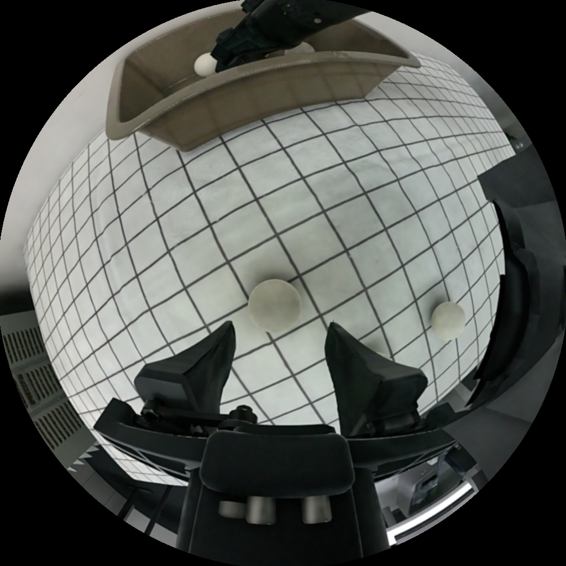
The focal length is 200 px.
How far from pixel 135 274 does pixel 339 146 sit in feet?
0.81

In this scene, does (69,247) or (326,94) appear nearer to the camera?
(326,94)

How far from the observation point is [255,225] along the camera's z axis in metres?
0.16

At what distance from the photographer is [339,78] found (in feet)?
0.36

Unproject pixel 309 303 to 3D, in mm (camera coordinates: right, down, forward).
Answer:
(23, 18, 168)

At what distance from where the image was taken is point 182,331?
0.17m

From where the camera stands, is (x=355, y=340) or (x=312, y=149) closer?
(x=355, y=340)

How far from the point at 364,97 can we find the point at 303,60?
5.69 inches

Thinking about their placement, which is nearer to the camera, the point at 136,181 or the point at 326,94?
the point at 326,94

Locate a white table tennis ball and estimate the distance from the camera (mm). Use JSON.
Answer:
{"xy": [273, 312], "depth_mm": 127}

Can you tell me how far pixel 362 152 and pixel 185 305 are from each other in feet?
0.77

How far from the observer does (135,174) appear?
0.520ft

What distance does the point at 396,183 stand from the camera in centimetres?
16.4

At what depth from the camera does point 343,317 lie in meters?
0.17

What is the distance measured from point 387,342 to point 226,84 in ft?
0.86

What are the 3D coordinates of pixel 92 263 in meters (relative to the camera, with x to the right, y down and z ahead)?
(-0.237, -0.024, 0.162)

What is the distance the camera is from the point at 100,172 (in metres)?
0.16

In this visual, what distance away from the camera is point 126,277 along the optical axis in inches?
6.45
